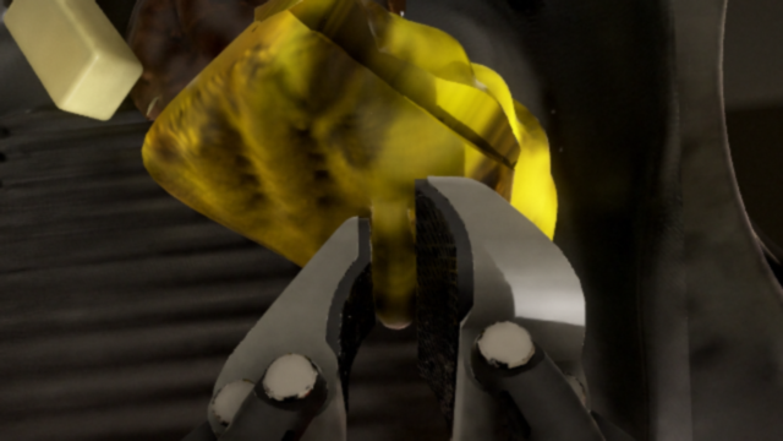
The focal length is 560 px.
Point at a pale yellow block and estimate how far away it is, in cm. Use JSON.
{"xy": [91, 54], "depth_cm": 30.9}
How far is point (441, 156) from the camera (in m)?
0.123
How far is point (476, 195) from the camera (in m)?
0.095
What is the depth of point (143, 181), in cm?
33.9
